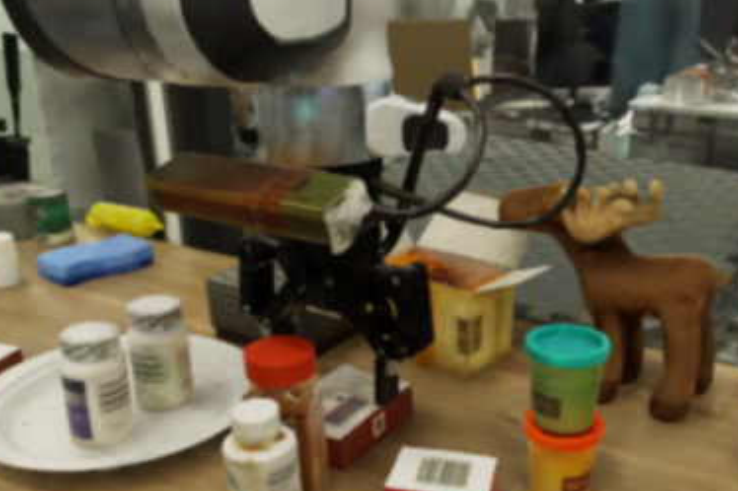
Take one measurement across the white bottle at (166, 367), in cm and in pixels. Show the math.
True size: about 4.3 cm
Edge pixels: (132, 371), (191, 365)
Size in pixels = sqrt((191 - 132)^2 + (371 - 365)^2) = 59 px
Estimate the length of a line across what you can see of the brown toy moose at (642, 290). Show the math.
True size: about 17.0 cm
Edge pixels: (593, 192), (695, 395)
Size in pixels = sqrt((695 - 593)^2 + (395 - 192)^2) = 227 px
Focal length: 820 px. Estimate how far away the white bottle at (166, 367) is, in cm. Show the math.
Distance = focal length * true size / size in pixels = 820 * 4.3 / 59 = 59.8 cm
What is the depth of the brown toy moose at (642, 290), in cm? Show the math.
Distance = focal length * true size / size in pixels = 820 * 17.0 / 227 = 61.4 cm
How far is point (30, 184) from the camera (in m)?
1.096
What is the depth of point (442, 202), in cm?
40.2
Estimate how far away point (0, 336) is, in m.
0.785
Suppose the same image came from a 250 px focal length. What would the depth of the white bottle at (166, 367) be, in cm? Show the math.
Distance = focal length * true size / size in pixels = 250 * 4.3 / 59 = 18.2 cm
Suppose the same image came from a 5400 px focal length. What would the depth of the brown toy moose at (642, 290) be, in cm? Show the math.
Distance = focal length * true size / size in pixels = 5400 * 17.0 / 227 = 404.4 cm
